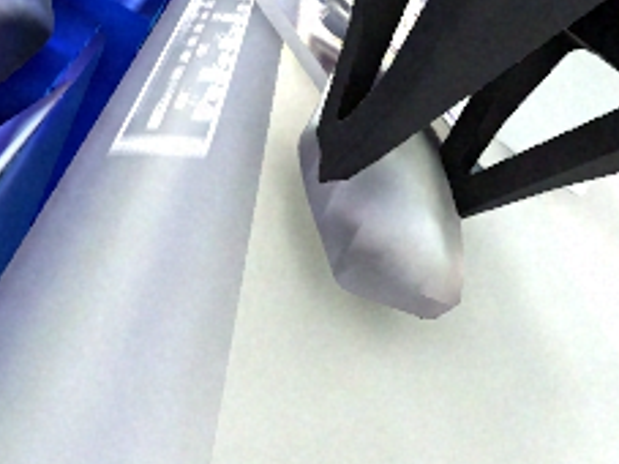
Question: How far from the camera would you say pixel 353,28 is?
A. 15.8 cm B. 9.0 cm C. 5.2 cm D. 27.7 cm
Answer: B

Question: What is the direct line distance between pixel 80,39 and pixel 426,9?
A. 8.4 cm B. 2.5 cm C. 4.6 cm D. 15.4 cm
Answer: D

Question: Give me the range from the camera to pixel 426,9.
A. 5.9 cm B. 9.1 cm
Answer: A

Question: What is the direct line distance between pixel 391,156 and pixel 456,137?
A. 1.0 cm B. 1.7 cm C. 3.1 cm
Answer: C

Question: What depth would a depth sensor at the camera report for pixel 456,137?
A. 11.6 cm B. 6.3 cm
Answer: A

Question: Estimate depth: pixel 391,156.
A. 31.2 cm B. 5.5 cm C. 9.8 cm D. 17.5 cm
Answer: C

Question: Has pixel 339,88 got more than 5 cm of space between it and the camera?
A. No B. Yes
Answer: B

